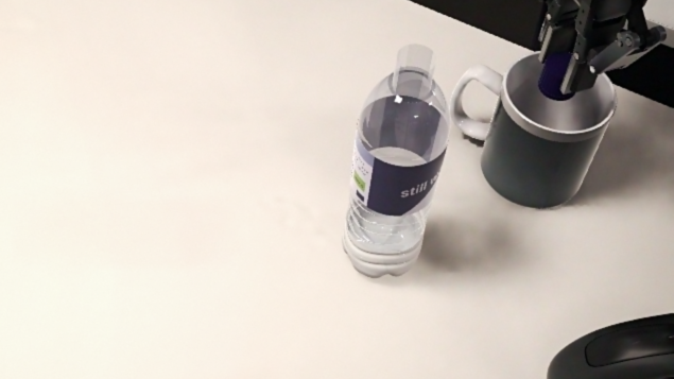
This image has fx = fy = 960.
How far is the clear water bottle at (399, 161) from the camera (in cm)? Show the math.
True size ≈ 6.1 cm
Edges: (353, 151), (440, 171)
Size in the image = √((440 − 353)² + (171 − 151)²) = 89 px
Distance from the camera = focal length × true size ÷ size in the image = 960 × 6.1 ÷ 89 = 65.8 cm
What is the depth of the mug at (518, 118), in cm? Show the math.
True size ≈ 12.4 cm
Edges: (454, 89), (594, 154)
Size in the image = √((594 − 454)² + (154 − 89)²) = 154 px
Distance from the camera = focal length × true size ÷ size in the image = 960 × 12.4 ÷ 154 = 77.3 cm
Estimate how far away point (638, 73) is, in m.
1.585
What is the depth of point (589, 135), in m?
0.730
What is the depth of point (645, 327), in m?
0.496
